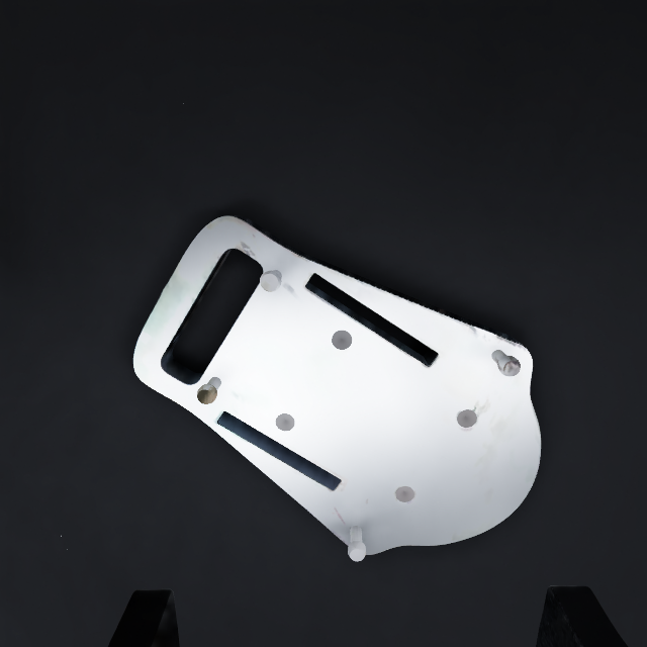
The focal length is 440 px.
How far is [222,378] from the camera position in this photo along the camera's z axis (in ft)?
0.950

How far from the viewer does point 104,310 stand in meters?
0.302

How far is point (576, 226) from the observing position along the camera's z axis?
0.278 metres

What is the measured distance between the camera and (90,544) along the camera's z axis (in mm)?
352

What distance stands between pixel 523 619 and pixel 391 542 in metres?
0.145

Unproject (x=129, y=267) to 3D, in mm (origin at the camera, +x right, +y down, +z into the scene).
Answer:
(-130, -38, 294)

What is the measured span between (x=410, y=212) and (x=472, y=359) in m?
0.101

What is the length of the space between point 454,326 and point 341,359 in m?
0.074

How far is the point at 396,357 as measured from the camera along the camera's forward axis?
282mm

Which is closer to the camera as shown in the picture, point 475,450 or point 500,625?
point 475,450

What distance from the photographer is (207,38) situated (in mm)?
258

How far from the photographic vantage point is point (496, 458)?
11.72 inches

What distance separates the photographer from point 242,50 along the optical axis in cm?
25.9

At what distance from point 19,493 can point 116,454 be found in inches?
3.50

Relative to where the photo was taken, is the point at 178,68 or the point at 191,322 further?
the point at 191,322

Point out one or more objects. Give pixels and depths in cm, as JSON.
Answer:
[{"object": "white metal plate", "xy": [462, 467], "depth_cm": 30.0}]

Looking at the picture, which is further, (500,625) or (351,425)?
(500,625)

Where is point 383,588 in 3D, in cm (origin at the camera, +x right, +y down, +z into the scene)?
(4.9, 21.4, 35.4)
